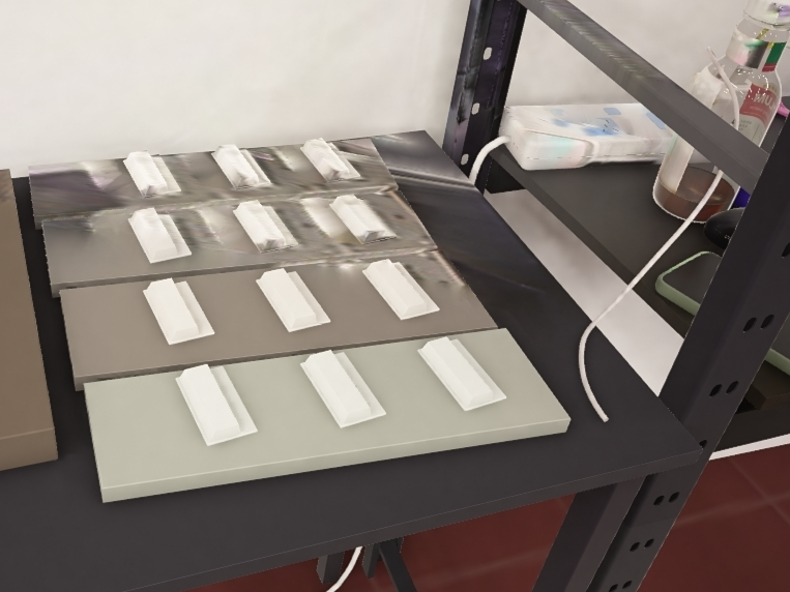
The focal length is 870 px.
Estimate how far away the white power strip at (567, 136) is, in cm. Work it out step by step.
Physical span ≈ 16.1 cm
Edges: (511, 138), (670, 134)
Span in pixels = √((670 − 511)² + (138 − 134)²) = 159 px
Depth = focal length × physical span / span in pixels = 870 × 16.1 / 159 = 88.1 cm
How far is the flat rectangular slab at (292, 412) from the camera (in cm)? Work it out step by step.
Physical span ≈ 30.7 cm
Edges: (93, 443), (539, 374)
Span in pixels = √((539 − 93)² + (443 − 374)²) = 451 px
Depth = focal length × physical span / span in pixels = 870 × 30.7 / 451 = 59.2 cm
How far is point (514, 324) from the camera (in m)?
0.68
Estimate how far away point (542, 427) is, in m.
0.58
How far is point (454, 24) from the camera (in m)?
0.89
